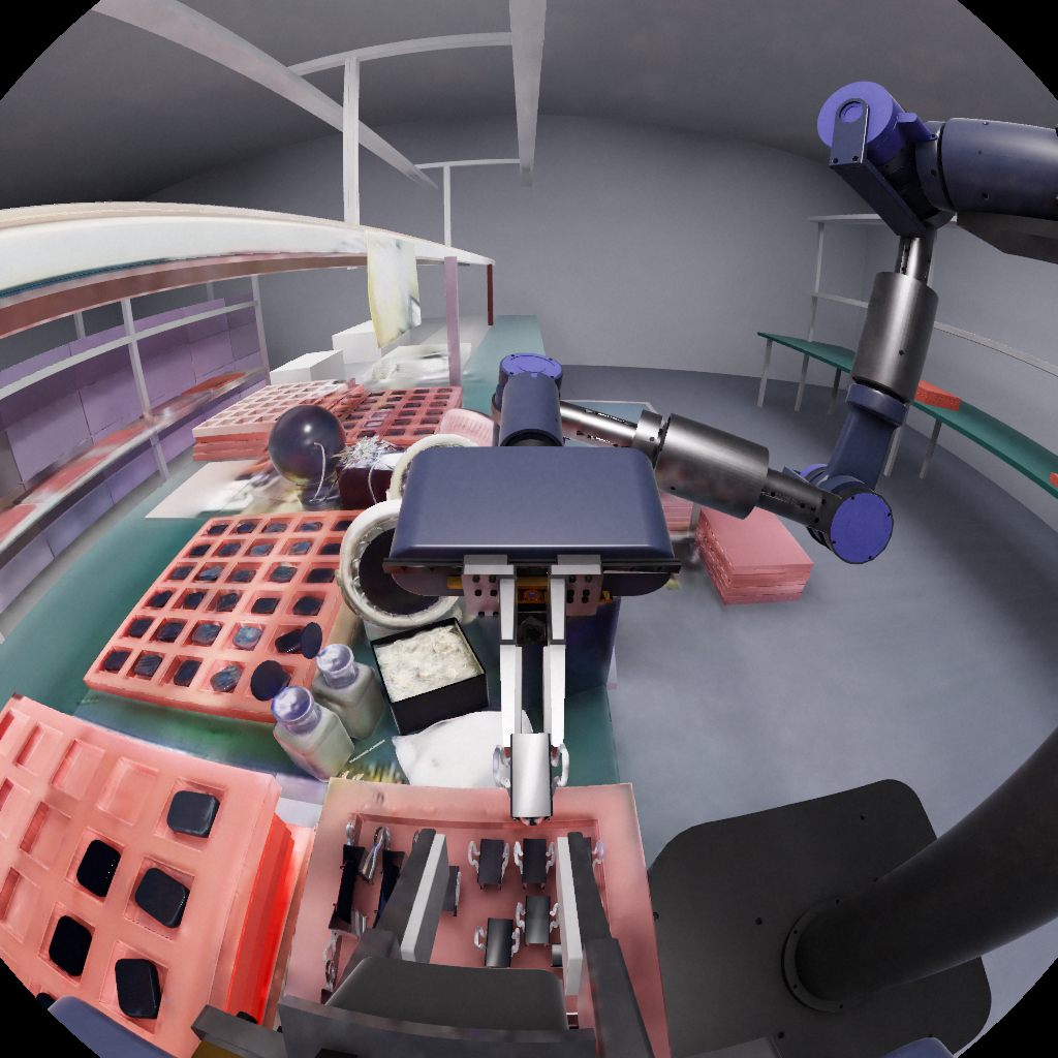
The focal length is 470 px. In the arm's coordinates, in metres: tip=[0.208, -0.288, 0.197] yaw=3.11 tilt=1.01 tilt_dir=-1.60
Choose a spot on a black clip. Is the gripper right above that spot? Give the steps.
Black clip: pixel (526, 752)
Spot straight below the gripper: (515, 937)
Error right in the image: about 0.008 m
Error up in the image: about 0.044 m
Image right, in the arm's axes = (cos(yaw), sin(yaw)) = (cos(3.11), sin(3.11)) = (-1.000, 0.032)
Image up, in the arm's axes = (-sin(yaw), cos(yaw)) = (-0.032, -1.000)
Move = error right * image right + error up * image up = 0.008 * (-1.000, 0.032) + 0.044 * (-0.032, -1.000) = (-0.009, -0.044) m
Target = tip + move = (0.208, -0.288) + (-0.009, -0.044) = (0.199, -0.332) m
Length of the move = sqrt((-0.009)^2 + (-0.044)^2) = 0.045 m
Lined up (within 0.02 m)? 0.045 >= 0.02, so no
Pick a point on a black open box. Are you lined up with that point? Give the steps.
Black open box: pixel (405, 713)
Spot straight below the gripper: (515, 937)
Error right in the image: about -0.111 m
Error up in the image: about 0.217 m
Image right, in the arm's axes = (cos(yaw), sin(yaw)) = (cos(3.11), sin(3.11)) = (-1.000, 0.032)
Image up, in the arm's axes = (-sin(yaw), cos(yaw)) = (-0.032, -1.000)
Move = error right * image right + error up * image up = -0.111 * (-1.000, 0.032) + 0.217 * (-0.032, -1.000) = (0.104, -0.221) m
Target = tip + move = (0.208, -0.288) + (0.104, -0.221) = (0.312, -0.509) m
Length of the move = sqrt(0.104^2 + (-0.221)^2) = 0.244 m
Lined up (within 0.02 m)? 0.244 >= 0.02, so no
